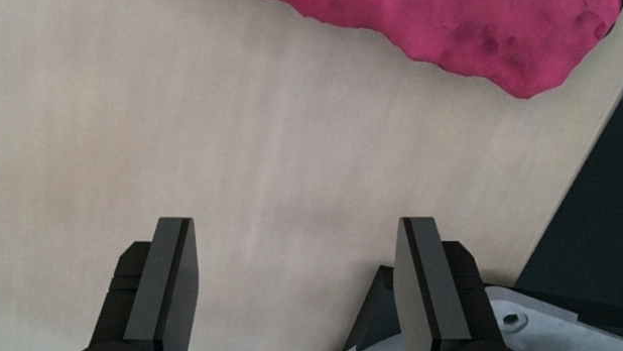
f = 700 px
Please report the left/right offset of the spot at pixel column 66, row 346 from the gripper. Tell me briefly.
128 millimetres to the left to line up with the spot at pixel column 66, row 346.

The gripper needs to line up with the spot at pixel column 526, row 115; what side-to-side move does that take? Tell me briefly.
Something like 108 millimetres to the right.

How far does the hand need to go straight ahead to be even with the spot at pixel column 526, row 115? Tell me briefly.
Estimated 171 millimetres.

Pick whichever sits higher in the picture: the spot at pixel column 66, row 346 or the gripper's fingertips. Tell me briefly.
In the picture, the gripper's fingertips appear higher than the spot at pixel column 66, row 346.

